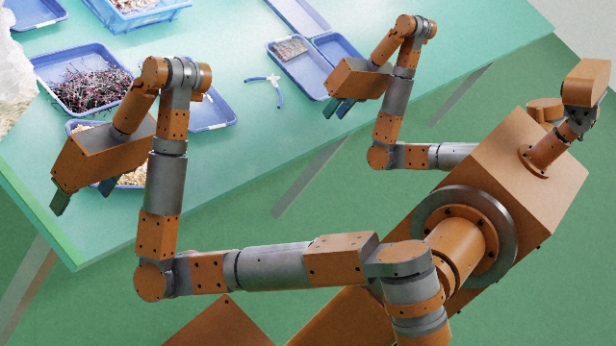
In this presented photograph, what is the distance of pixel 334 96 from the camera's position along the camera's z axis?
5.866 feet

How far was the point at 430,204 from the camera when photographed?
47.30 inches

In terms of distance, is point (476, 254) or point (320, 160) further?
point (320, 160)

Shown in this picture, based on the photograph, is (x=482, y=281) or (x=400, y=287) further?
(x=482, y=281)

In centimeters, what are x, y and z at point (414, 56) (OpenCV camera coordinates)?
(23.7, -26.1, 174.9)

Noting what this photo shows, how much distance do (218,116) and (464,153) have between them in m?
0.561

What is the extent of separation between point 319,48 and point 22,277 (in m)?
1.088

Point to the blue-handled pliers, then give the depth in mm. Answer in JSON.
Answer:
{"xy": [271, 80], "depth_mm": 2008}

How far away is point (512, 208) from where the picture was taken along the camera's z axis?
3.867 ft

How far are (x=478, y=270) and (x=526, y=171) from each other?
7.26 inches

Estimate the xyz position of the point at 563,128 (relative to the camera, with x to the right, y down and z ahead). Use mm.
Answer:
(398, -70, 1221)

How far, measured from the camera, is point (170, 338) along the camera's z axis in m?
1.946

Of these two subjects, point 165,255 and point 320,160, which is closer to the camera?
point 165,255

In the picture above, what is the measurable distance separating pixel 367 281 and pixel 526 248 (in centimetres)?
30.2

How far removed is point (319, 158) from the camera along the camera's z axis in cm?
267.6

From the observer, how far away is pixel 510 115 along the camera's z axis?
1.350m

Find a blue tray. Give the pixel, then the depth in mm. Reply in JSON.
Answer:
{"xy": [304, 70], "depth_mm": 2133}

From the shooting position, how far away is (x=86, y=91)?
1.567m

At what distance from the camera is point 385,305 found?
1035mm
